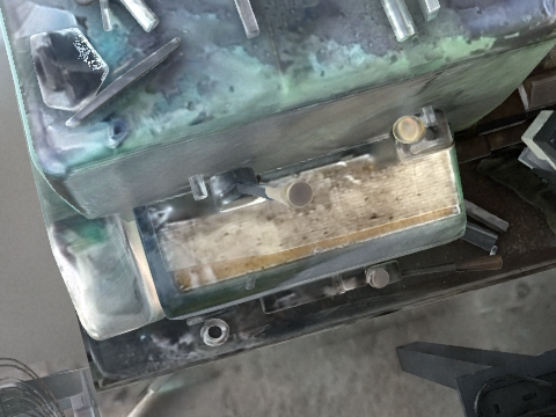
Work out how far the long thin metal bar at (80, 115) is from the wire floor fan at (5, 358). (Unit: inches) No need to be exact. Approximately 27 inches.
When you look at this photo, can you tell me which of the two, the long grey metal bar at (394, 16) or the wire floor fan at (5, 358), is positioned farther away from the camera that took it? The wire floor fan.
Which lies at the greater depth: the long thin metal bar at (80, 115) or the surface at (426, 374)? The surface at (426, 374).
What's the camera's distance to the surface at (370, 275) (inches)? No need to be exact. Approximately 31 inches.
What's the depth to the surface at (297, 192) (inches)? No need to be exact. Approximately 22 inches.
